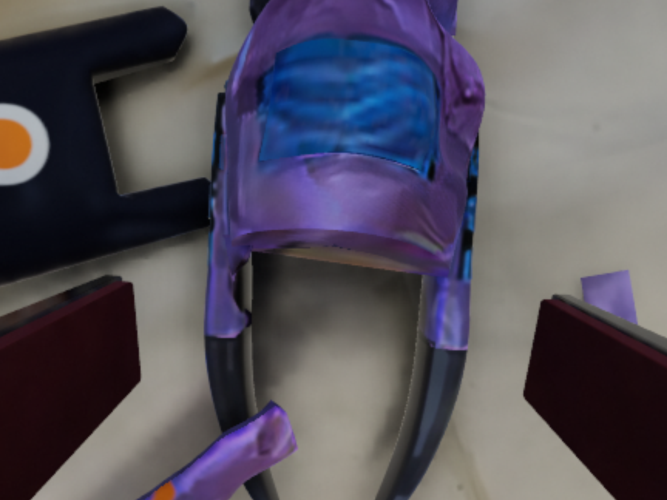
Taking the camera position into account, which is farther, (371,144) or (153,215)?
(153,215)

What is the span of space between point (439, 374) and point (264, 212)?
57 millimetres

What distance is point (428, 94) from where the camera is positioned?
62mm

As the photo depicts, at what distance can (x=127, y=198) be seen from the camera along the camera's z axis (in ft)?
0.314

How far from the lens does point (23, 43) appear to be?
9.5 cm

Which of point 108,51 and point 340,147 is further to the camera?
point 108,51

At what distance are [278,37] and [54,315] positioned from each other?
2.41 inches

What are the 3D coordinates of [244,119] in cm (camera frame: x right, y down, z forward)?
(-1.8, -2.6, 7.0)

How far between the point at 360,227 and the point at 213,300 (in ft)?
0.144

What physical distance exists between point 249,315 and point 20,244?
0.066 meters

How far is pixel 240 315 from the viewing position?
84 millimetres

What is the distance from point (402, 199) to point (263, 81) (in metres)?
0.036

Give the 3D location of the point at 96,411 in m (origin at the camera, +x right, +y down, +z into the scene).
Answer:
(-0.043, 0.029, 0.059)

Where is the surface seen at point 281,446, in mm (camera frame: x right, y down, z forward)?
(-11, 42, 71)

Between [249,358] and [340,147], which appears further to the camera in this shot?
[249,358]

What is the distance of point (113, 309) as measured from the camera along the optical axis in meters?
0.064

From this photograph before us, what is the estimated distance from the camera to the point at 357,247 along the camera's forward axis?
6.8 centimetres

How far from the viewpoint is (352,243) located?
0.065 m

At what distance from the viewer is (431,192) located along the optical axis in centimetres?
6.9

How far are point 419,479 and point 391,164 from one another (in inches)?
2.96

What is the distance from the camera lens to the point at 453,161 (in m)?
0.076
